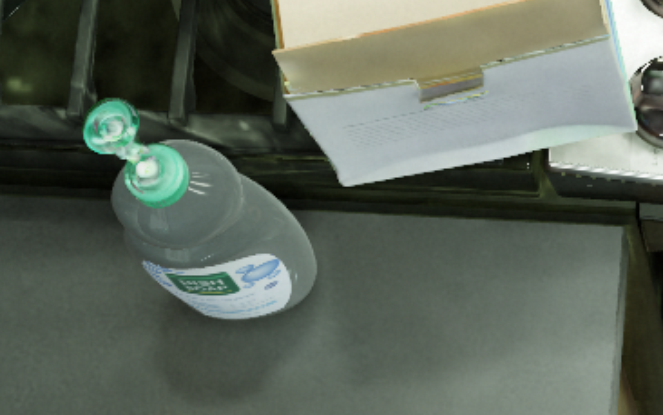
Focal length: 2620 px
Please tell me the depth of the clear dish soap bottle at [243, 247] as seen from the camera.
1.36 m.

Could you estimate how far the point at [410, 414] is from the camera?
1.46 m.

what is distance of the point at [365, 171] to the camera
1.37 m.

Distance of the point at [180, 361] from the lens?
1.49 m.

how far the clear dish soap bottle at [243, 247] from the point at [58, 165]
0.17 m.

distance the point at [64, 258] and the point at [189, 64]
0.16 m.

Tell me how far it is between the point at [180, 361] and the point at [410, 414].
0.14 m.

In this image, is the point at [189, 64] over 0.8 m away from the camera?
Yes.

